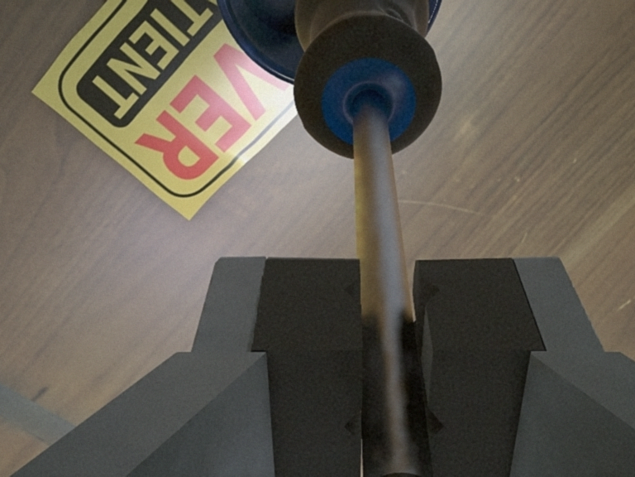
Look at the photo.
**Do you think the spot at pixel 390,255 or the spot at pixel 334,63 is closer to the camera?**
The spot at pixel 390,255.

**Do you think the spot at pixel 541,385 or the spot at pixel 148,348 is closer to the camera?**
The spot at pixel 541,385.

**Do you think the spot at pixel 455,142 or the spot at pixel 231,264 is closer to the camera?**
The spot at pixel 231,264.

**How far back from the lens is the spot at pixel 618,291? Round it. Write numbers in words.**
Eighteen inches.

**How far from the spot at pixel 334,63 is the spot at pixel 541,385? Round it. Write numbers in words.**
Three inches.

